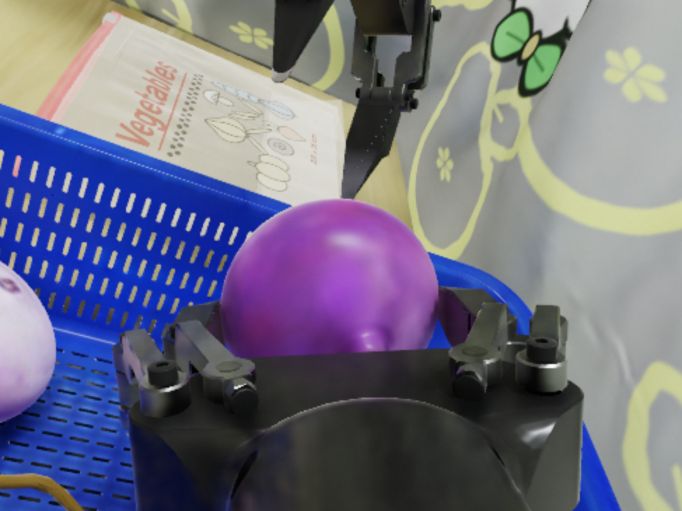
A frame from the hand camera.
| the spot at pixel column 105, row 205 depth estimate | 276 mm |
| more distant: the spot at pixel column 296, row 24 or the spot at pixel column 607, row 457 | the spot at pixel column 607, row 457 |
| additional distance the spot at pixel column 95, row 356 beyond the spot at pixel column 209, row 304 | 104 mm |
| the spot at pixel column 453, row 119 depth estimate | 536 mm |
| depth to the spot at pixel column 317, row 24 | 205 mm |
